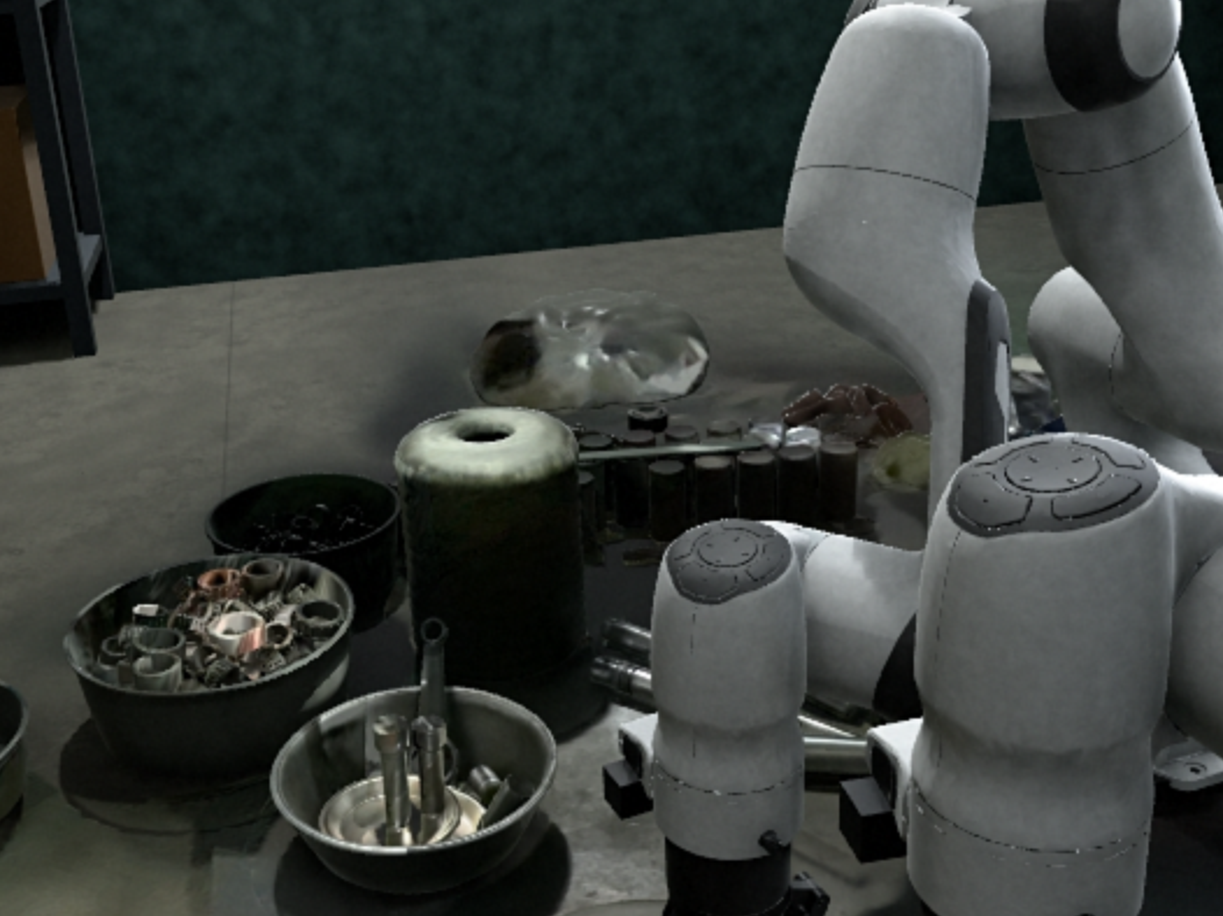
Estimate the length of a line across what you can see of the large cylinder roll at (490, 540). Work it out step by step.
Real size ~ 26.3 cm
Edge pixels: (484, 407), (497, 681)
Apparent size = sqrt((497 - 484)**2 + (681 - 407)**2) = 274 px
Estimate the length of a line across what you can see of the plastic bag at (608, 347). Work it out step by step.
Real size ~ 33.5 cm
Edge pixels: (472, 354), (706, 343)
Apparent size = sqrt((706 - 472)**2 + (354 - 343)**2) = 234 px
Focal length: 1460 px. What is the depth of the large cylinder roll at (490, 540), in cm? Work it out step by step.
Depth = focal length * real size / apparent size = 1460 * 26.3 / 274 = 140.1 cm
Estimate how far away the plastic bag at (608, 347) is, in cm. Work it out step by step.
Depth = focal length * real size / apparent size = 1460 * 33.5 / 234 = 209.0 cm
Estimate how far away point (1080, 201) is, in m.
1.018
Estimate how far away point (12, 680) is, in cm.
145.2
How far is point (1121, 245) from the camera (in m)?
1.021
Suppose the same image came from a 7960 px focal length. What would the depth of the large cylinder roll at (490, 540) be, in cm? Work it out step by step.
Depth = focal length * real size / apparent size = 7960 * 26.3 / 274 = 764.0 cm
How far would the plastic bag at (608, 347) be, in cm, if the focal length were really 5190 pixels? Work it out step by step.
Depth = focal length * real size / apparent size = 5190 * 33.5 / 234 = 743.0 cm
